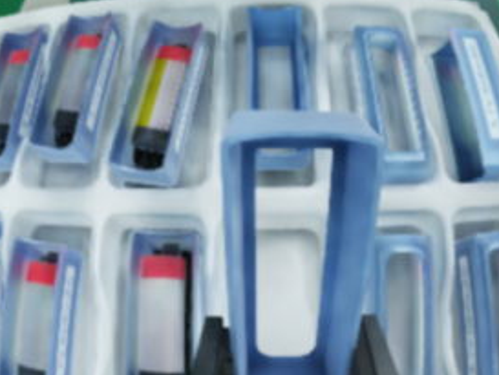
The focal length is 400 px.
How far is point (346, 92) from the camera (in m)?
0.199
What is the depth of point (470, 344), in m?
0.143
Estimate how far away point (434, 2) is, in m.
0.200
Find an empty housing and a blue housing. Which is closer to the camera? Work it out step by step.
Empty housing: at (472, 357), depth ≈ 14.0 cm
Blue housing: at (350, 260), depth ≈ 8.1 cm
Depths: 8.1 < 14.0
Closer: blue housing
